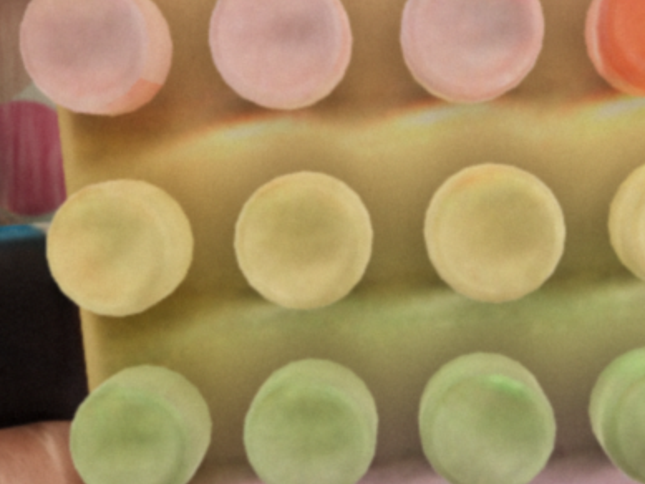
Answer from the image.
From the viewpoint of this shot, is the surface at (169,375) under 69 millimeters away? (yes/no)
No
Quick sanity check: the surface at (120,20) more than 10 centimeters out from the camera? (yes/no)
No
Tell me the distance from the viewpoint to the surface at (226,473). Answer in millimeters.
95 millimeters
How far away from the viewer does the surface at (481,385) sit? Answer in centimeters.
8.1 centimeters
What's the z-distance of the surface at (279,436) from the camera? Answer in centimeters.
8.5 centimeters
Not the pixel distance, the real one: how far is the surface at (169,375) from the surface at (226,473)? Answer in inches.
0.5 inches
